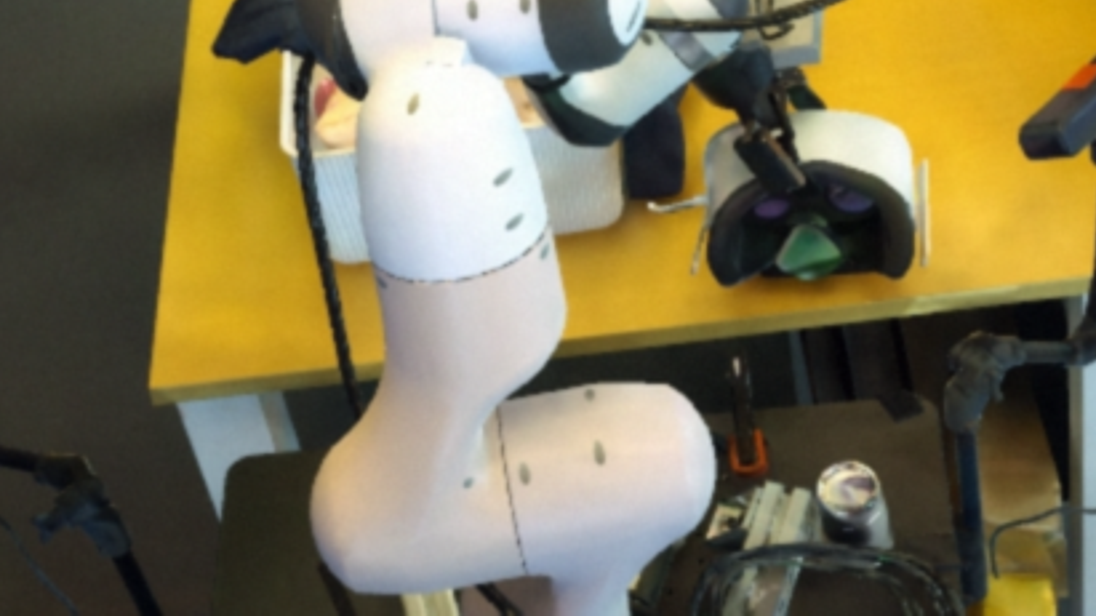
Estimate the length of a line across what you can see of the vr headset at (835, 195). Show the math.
Physical size ≈ 18.7 cm
Edges: (707, 201), (927, 191)
Size in the image = √((927 − 707)² + (201 − 191)²) = 220 px
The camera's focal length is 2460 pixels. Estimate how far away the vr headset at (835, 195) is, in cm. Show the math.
Depth = focal length × physical size / size in the image = 2460 × 18.7 / 220 = 209.1 cm
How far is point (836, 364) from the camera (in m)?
2.65
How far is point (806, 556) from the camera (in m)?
1.89
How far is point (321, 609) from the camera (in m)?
1.97
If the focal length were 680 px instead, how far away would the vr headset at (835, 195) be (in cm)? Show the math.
Depth = focal length × physical size / size in the image = 680 × 18.7 / 220 = 57.8 cm
